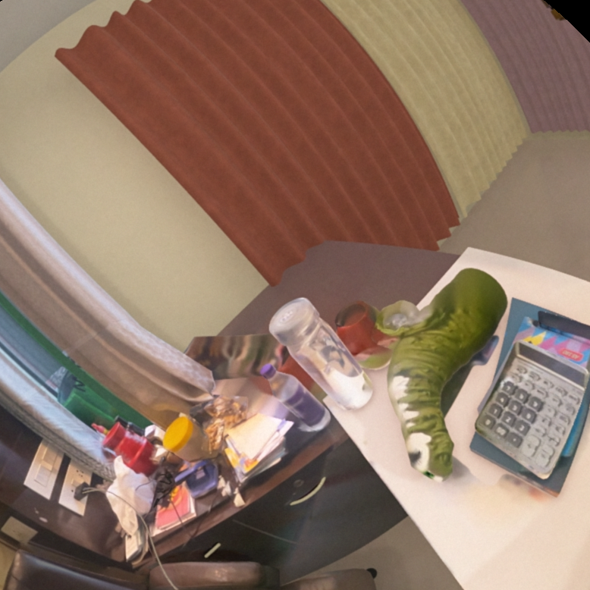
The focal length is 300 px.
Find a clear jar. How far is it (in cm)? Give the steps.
Position in the image: (322, 365)
Edge pixels: (314, 379), (347, 350)
Size in the image = sqrt((347 - 314)**2 + (379 - 350)**2) = 44 px
True size ~ 8.0 cm
Distance = focal length * true size / size in the image = 300 * 8.0 / 44 = 54.5 cm
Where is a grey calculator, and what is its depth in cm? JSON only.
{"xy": [547, 386], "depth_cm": 27.8}
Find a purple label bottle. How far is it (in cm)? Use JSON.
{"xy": [297, 400], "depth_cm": 57.7}
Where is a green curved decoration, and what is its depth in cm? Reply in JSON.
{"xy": [462, 319], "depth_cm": 40.9}
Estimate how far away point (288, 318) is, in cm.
47.8
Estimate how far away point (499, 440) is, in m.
0.294
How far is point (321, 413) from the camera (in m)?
0.616
